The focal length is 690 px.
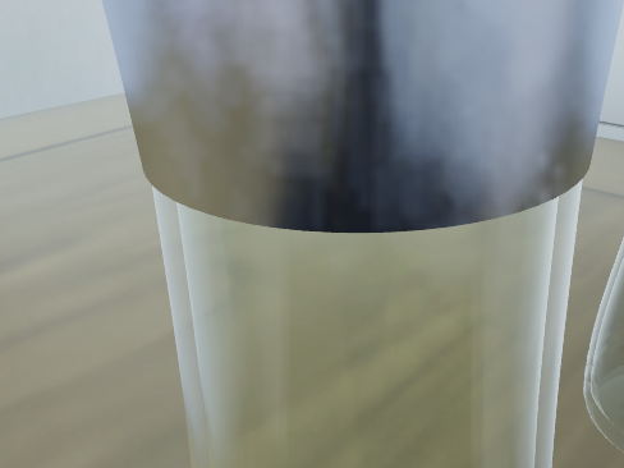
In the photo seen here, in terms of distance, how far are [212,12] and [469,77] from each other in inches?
0.64

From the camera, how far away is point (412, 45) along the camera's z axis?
4.1 cm

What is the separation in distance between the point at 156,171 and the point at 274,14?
0.019 meters

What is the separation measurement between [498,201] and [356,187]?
10 mm

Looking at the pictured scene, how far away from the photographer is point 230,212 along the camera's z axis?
0.163 ft

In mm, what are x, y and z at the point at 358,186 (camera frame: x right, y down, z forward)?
(3, -3, 45)

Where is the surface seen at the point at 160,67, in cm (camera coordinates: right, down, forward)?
(-1.0, -1.1, 4.8)

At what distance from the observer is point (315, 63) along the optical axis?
42 millimetres

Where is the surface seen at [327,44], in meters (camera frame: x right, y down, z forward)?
(0.001, -0.011, 0.041)

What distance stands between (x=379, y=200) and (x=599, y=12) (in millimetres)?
20

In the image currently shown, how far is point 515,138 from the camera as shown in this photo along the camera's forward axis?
0.150 ft

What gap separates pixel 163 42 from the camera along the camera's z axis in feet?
0.152

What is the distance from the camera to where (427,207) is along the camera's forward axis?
0.046 metres

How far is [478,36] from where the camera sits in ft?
0.135

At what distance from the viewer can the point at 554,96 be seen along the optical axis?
0.046 meters

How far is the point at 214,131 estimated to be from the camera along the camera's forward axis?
4.7 cm
